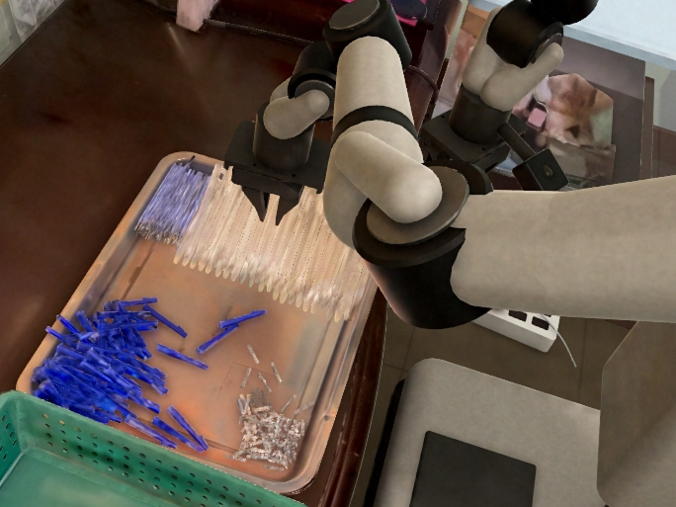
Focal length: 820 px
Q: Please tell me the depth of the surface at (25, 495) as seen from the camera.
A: ~28.4 inches
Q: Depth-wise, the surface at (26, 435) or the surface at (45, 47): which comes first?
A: the surface at (26, 435)
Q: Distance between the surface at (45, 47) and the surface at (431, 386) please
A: ~27.7 inches
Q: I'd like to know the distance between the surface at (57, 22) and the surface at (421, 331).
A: ~29.9 inches
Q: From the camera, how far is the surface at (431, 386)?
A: ~43.7 inches
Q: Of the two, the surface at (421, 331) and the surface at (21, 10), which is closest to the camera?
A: the surface at (21, 10)
